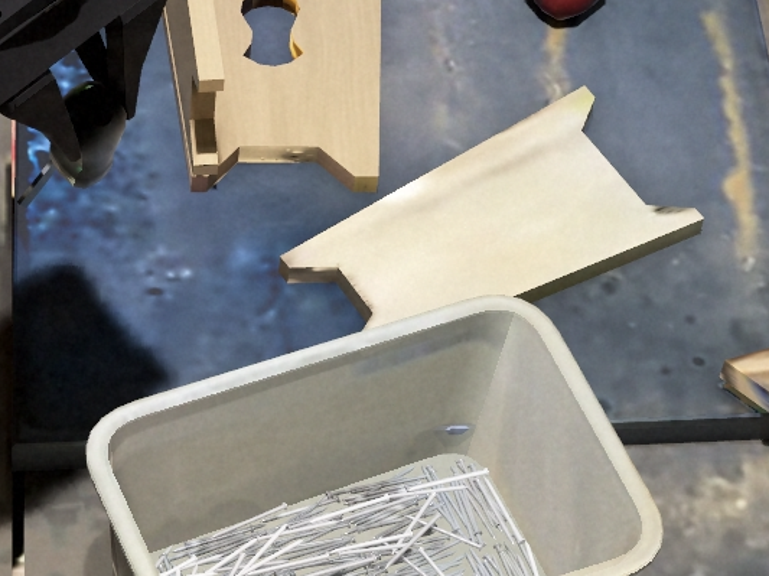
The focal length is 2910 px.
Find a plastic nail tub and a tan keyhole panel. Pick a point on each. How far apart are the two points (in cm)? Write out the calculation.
Plastic nail tub: pixel (560, 449), depth ≈ 105.8 cm
Tan keyhole panel: pixel (221, 74), depth ≈ 111.3 cm
Gap across the image ≈ 18.8 cm
Depth gap = 111.3 - 105.8 = 5.5 cm
Straight-line distance = √(gap across the image² + depth gap²) = √(18.8² + 5.5²) = 19.6 cm
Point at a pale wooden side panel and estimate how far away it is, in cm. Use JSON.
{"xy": [514, 186], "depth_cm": 116.5}
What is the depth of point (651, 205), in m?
1.164
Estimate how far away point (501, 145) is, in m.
1.178
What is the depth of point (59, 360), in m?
1.106
